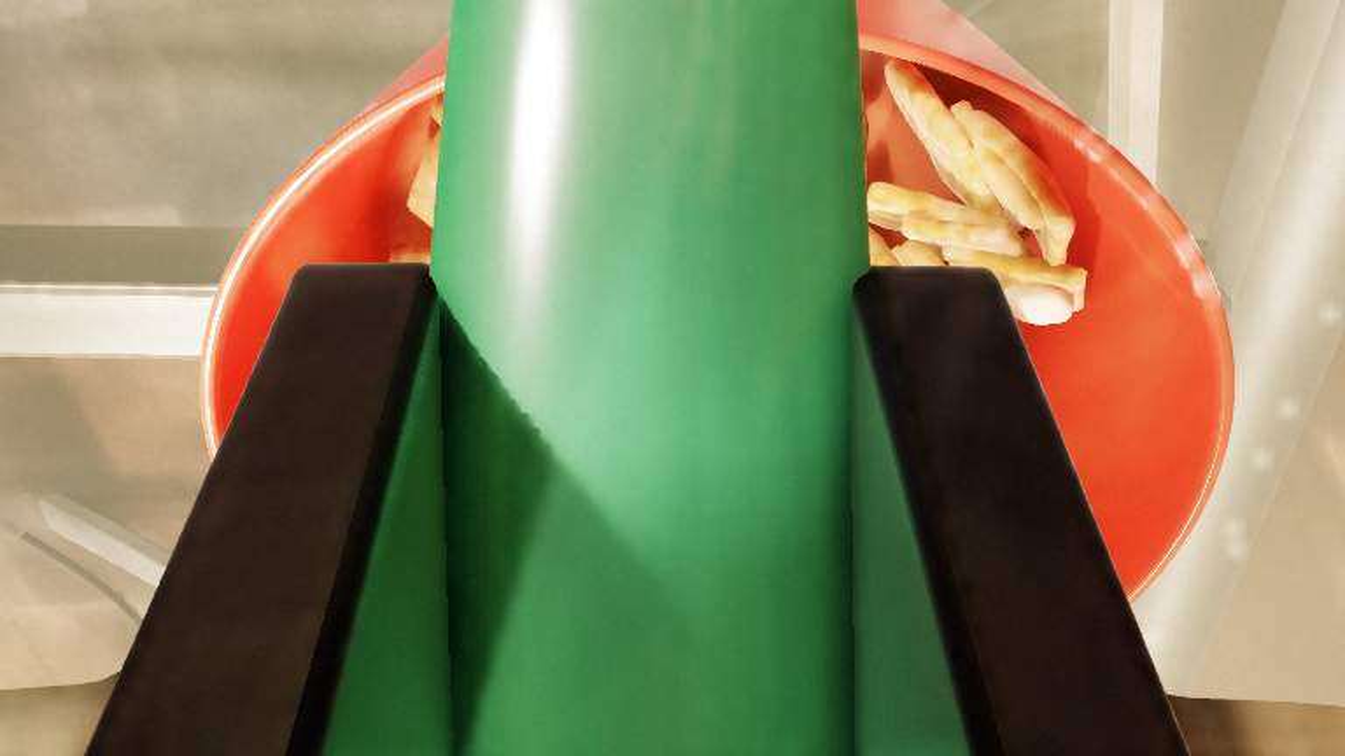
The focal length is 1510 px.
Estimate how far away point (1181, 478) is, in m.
0.184
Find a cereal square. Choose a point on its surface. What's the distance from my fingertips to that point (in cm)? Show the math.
Where the fingertips would meet: at (648, 418), depth: about 7.6 cm
Cereal square: at (981, 170), depth: about 18.1 cm
Ahead = object depth - fingertip depth = 18.1 - 7.6 = 10.5 cm
Right of the fingertips: about 3.8 cm
Down from the fingertips: about -2.7 cm
Straight-line distance = sqrt(ahead^2 + right^2 + down^2) = sqrt(10.5^2 + 3.8^2 + (-2.7)^2) = 11.5 cm
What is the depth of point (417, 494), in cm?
6.3
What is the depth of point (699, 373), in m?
0.068
